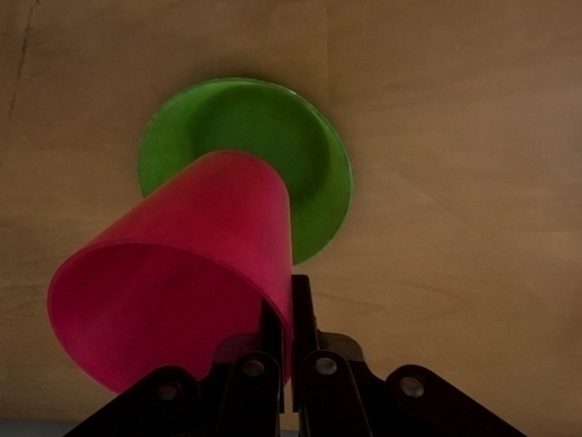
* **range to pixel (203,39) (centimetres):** 20.7
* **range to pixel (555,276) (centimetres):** 27.5
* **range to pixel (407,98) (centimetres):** 21.6
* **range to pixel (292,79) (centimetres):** 21.5
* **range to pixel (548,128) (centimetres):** 21.8
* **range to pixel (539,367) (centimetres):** 32.5
